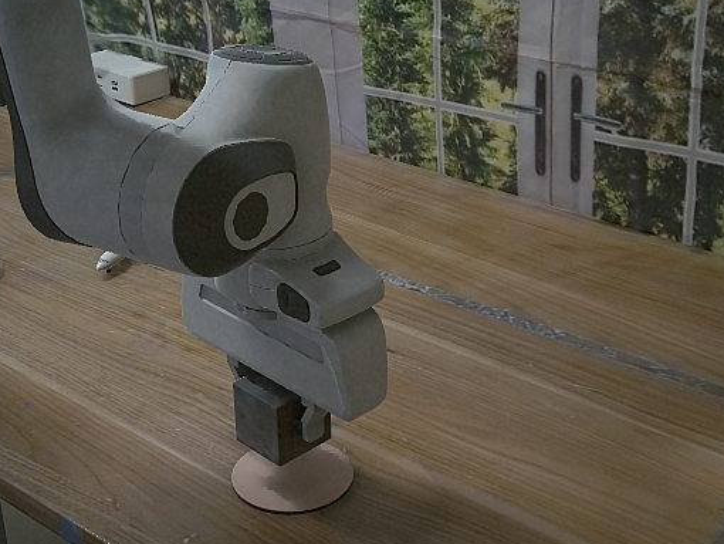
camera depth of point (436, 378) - 115 centimeters
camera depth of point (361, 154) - 165 centimeters
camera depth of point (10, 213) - 149 centimeters
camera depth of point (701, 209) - 138 centimeters
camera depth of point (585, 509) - 98 centimeters
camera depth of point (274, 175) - 81 centimeters
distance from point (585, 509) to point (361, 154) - 78 centimeters
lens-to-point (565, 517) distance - 97 centimeters
